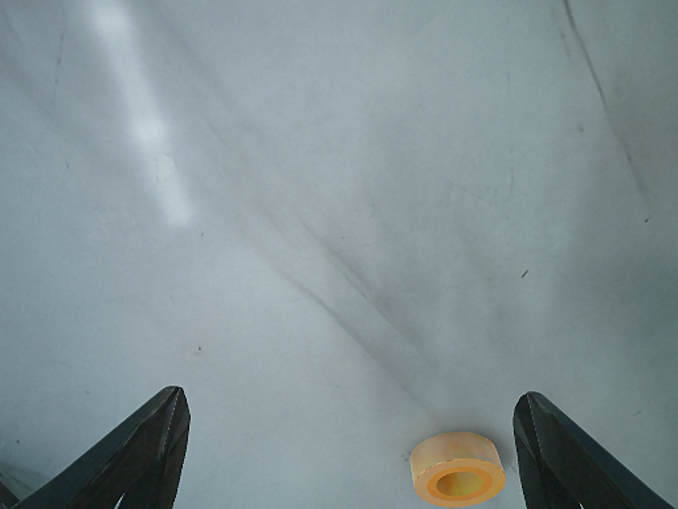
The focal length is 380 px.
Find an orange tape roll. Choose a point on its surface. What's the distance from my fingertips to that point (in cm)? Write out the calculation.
Where the fingertips would meet: pixel (349, 410), depth ≈ 9.9 cm
Orange tape roll: pixel (462, 459), depth ≈ 20.2 cm
Forward = object depth − fingertip depth = 20.2 − 9.9 = 10.3 cm
Right of the fingertips ≈ 6.3 cm
Down from the fingertips ≈ 6.8 cm
Total distance = √(forward² + right² + down²) = √(10.3² + 6.3² + 6.8²) = 13.9 cm
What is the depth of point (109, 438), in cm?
7.7
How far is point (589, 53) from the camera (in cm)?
11.6
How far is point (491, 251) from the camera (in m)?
0.153
